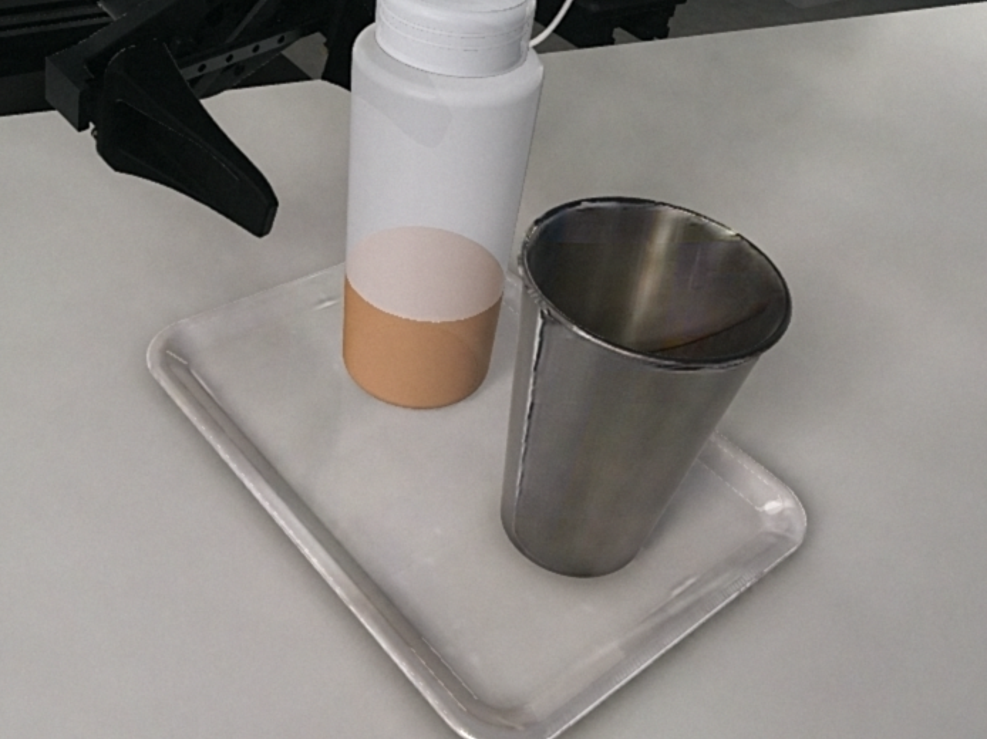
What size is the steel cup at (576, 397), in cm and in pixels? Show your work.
True size ≈ 13.1 cm
Endpoints: (500, 513), (700, 213)
Apparent size = sqrt((700 - 500)^2 + (513 - 213)^2) = 361 px
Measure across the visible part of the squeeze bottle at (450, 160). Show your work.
True size ≈ 6.6 cm
Endpoints: (350, 135), (524, 179)
Apparent size = sqrt((524 - 350)^2 + (179 - 135)^2) = 179 px
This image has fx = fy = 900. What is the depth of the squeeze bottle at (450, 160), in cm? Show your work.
Distance = focal length * true size / apparent size = 900 * 6.6 / 179 = 33.2 cm
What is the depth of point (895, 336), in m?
0.50
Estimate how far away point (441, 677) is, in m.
0.31
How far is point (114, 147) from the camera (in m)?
0.35
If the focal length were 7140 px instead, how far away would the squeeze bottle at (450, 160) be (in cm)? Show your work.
Distance = focal length * true size / apparent size = 7140 * 6.6 / 179 = 263.3 cm
